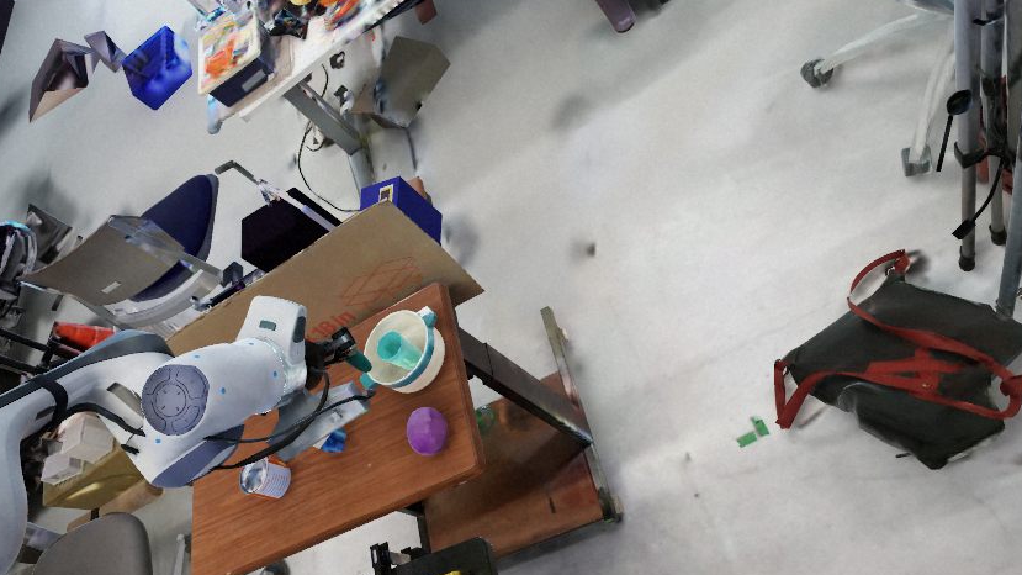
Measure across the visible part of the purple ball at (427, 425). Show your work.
Real span ~ 6.9 cm
Opposite edges: (427, 407), (427, 455)
Span in pixels = 455 - 407 = 48 px
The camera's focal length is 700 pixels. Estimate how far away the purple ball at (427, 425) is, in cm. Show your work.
Depth = focal length * real span / span in pixels = 700 * 6.9 / 48 = 100.6 cm
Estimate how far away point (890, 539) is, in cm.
134.4
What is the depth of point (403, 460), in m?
1.07
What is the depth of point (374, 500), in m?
1.07
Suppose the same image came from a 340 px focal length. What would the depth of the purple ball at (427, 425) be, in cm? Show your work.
Depth = focal length * real span / span in pixels = 340 * 6.9 / 48 = 48.9 cm
